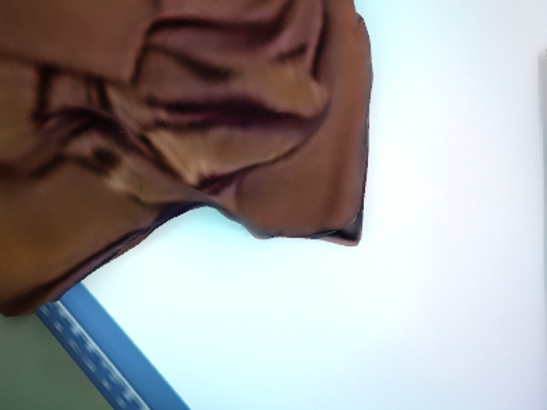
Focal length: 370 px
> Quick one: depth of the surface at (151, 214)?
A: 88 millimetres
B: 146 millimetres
B
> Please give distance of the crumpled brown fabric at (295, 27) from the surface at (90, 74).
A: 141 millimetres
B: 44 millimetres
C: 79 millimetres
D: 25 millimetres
C
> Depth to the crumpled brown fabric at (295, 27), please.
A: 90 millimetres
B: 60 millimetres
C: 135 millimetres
C
